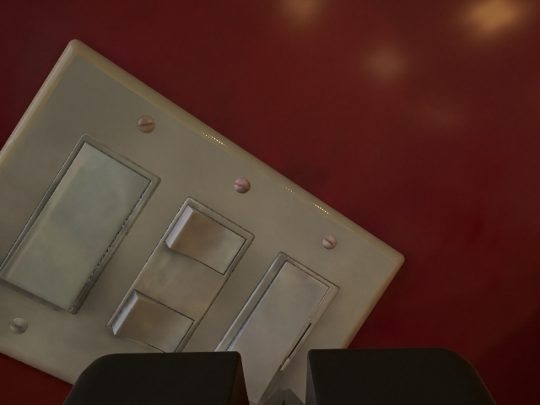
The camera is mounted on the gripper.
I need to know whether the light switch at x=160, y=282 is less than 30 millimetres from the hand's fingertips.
no
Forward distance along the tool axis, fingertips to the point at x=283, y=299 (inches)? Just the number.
1.3
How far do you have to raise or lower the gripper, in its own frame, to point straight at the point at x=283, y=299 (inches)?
up 0.9
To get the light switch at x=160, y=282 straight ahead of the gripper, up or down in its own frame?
up
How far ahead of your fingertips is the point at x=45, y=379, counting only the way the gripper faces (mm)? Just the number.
14
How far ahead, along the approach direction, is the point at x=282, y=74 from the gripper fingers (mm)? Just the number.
69
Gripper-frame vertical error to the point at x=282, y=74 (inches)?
up 4.5
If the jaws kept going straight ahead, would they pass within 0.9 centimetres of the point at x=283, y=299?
no
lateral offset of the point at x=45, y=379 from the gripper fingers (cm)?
left 10.3
